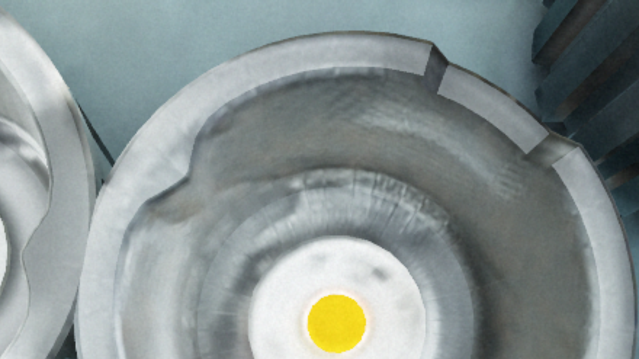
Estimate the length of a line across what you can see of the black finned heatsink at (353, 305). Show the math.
Actual size ≈ 6.0 cm
Edge pixels: (75, 305), (637, 305)
Apparent size = 637 − 75 = 562 px
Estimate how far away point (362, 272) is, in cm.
13.8
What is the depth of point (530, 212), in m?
0.116
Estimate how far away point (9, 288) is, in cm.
14.0
